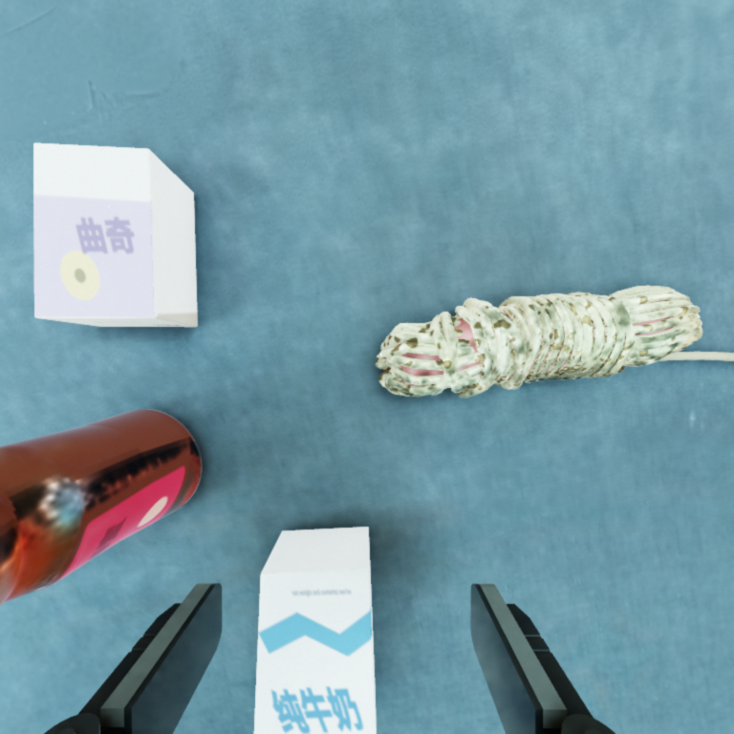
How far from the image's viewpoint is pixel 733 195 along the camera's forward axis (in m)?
0.183

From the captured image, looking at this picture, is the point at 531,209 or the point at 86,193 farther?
the point at 531,209

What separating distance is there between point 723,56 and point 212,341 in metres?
0.372

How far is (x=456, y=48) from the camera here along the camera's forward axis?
181 mm

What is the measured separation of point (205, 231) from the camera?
18.2 cm

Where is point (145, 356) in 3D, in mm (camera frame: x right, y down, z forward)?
(-143, -7, 184)

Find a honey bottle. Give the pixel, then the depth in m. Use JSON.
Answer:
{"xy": [50, 529], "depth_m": 0.101}

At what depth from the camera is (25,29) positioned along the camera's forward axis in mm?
180

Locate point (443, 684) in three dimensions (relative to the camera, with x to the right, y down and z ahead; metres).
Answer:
(0.051, 0.210, 0.188)

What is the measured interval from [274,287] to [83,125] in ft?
0.518

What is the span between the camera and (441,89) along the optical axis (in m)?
0.181

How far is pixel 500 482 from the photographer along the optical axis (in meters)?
0.186

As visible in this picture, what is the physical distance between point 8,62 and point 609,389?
436 millimetres

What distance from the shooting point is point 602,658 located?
18.8 centimetres

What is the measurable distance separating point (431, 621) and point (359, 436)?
131mm

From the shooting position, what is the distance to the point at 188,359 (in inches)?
7.24

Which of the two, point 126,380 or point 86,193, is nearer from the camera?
point 86,193
